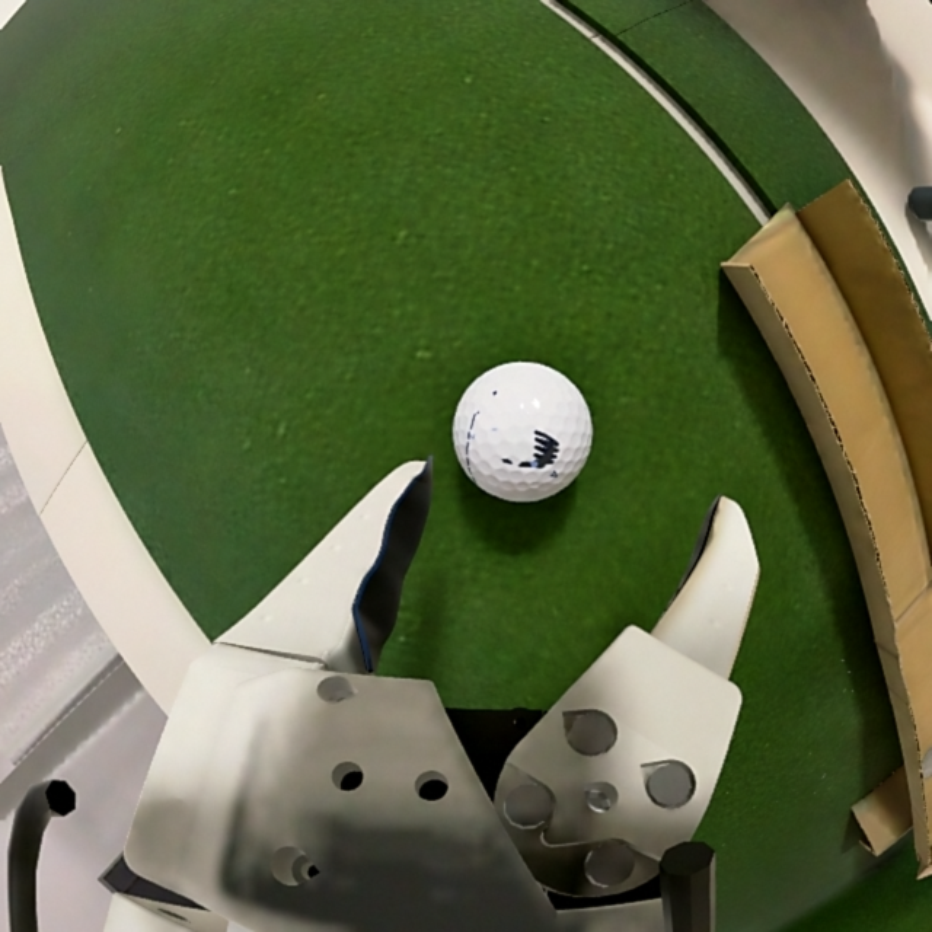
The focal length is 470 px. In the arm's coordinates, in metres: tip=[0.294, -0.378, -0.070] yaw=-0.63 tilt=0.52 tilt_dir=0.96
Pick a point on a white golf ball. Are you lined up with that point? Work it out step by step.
White golf ball: pixel (508, 425)
Going straight down, the gripper lands at: (493, 463)
Offset right in the picture ≈ 0.004 m
Offset up in the picture ≈ 0.010 m
Picture right, in the arm's axes = (cos(yaw), sin(yaw)) = (cos(-0.63), sin(-0.63)) = (0.808, -0.589)
Picture up, in the arm's axes = (-sin(yaw), cos(yaw)) = (0.589, 0.808)
Move = offset right × picture right + offset up × picture up = 0.004 × (0.808, -0.589) + 0.010 × (0.589, 0.808) = (0.009, 0.006) m
Target = tip + move = (0.294, -0.378) + (0.009, 0.006) = (0.303, -0.372) m
Length of the move = √(0.009² + 0.006²) = 0.011 m
Lined up (within 0.02 m)? 0.011 < 0.02, so yes
